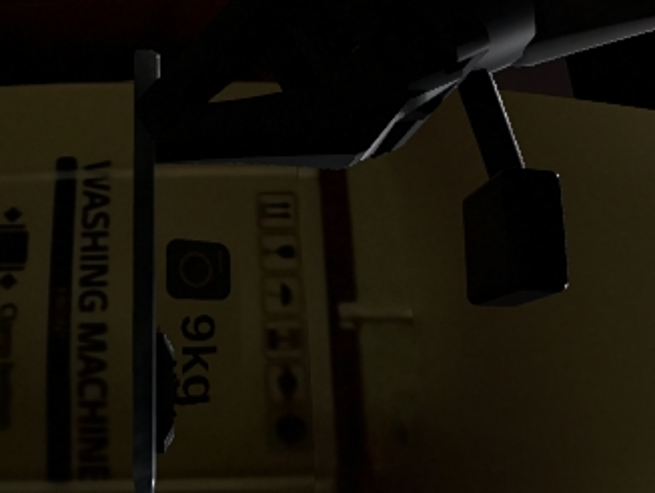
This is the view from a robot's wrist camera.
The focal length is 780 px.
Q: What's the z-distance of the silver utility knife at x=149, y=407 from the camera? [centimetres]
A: about 22.7 centimetres
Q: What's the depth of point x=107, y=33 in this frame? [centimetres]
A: about 143.6 centimetres
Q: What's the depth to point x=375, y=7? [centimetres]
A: about 27.7 centimetres
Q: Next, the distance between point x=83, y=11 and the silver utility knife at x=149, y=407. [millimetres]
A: about 1292 millimetres
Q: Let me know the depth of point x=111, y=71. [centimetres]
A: about 156.9 centimetres
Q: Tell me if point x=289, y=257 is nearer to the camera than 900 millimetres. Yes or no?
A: no
